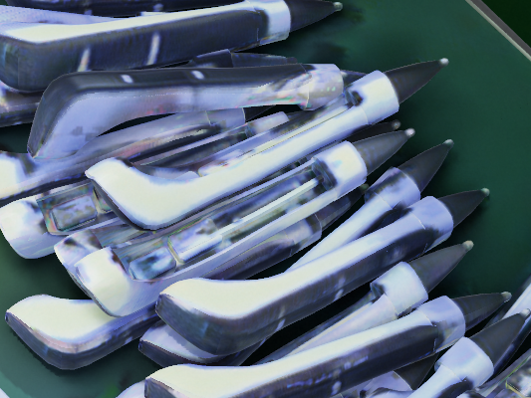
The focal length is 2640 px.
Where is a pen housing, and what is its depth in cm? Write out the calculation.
Location: (343, 117)
Endpoints: (106, 203), (398, 107)
Size in pixels = sqrt((398 - 106)^2 + (203 - 107)^2) = 307 px
True size: about 14.8 cm
Depth = focal length * true size / size in pixels = 2640 * 14.8 / 307 = 127.3 cm
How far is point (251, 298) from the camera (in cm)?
118.4
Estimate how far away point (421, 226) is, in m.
1.234
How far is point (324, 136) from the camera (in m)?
1.235
